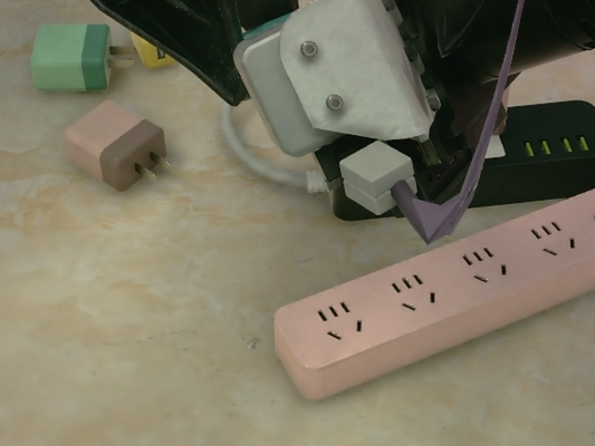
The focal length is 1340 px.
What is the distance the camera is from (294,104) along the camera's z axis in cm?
44.1

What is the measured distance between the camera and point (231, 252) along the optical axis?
742 mm

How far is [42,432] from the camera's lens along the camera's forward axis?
2.159 ft

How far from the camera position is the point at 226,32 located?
1.911ft

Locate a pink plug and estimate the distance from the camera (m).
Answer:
(103,144), 0.767 m

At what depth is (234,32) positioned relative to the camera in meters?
0.577

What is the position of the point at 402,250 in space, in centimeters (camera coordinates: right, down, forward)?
(5.8, 1.5, 74.1)

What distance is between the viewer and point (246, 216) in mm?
762

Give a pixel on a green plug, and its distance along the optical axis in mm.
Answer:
(73, 67), 825 mm

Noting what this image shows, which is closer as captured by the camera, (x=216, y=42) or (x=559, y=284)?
(x=216, y=42)

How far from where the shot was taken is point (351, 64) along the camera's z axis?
0.437 metres

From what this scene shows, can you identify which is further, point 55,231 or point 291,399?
point 55,231

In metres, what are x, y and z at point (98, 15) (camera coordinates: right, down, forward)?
(-0.134, -0.140, 0.900)

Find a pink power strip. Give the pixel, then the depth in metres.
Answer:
(586, 254), 0.696 metres

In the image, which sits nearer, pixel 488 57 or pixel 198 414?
pixel 488 57

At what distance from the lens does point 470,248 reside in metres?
0.701

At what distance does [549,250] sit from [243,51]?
31.1 centimetres

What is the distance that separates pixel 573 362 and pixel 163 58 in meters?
0.334

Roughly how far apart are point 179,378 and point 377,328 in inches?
4.14

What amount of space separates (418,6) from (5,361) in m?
0.317
